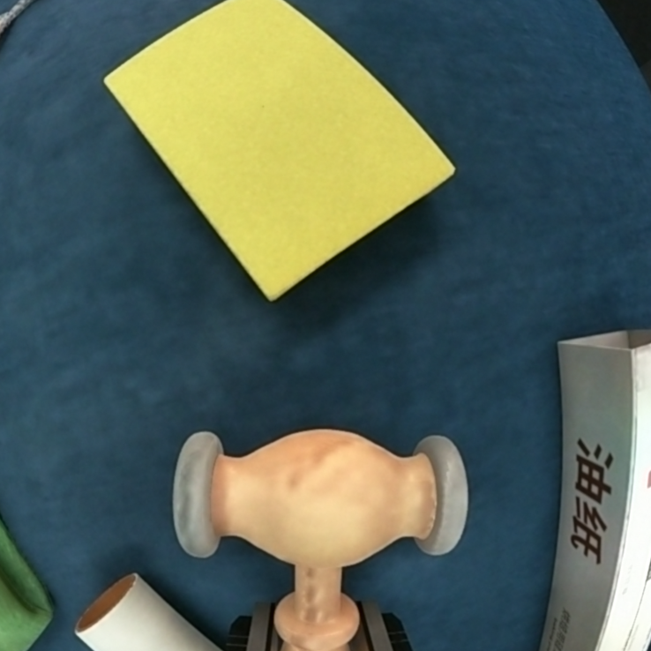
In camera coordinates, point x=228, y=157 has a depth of 0.101 m.
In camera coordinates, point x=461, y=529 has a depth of 0.081 m.
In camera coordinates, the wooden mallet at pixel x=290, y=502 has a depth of 0.078 m.
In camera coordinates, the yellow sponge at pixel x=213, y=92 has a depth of 0.102 m.
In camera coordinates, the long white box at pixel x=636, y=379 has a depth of 0.093 m.
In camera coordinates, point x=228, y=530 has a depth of 0.083 m.
